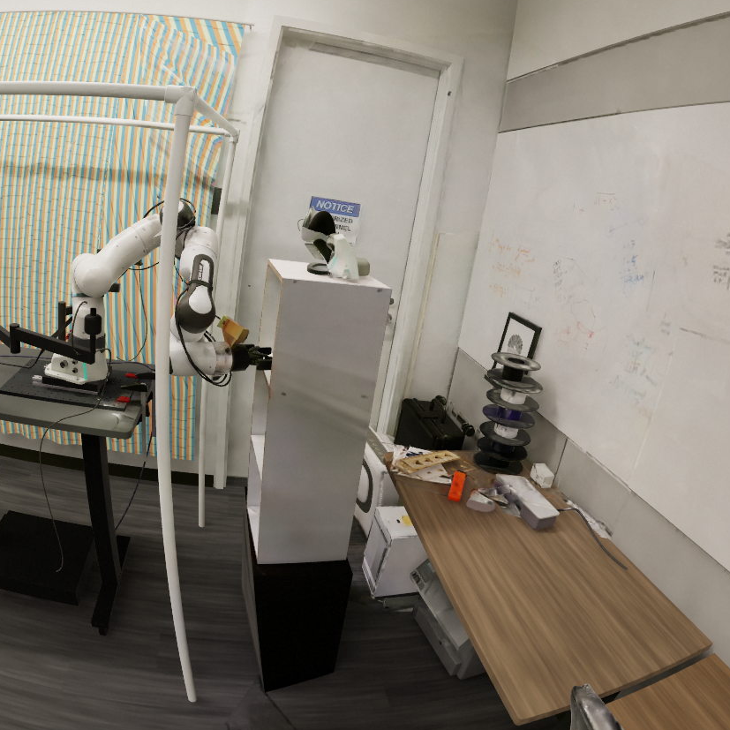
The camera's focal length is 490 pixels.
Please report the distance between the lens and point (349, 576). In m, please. 1.51 m.
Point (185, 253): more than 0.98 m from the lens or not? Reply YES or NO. YES.
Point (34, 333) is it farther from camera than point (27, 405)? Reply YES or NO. NO.
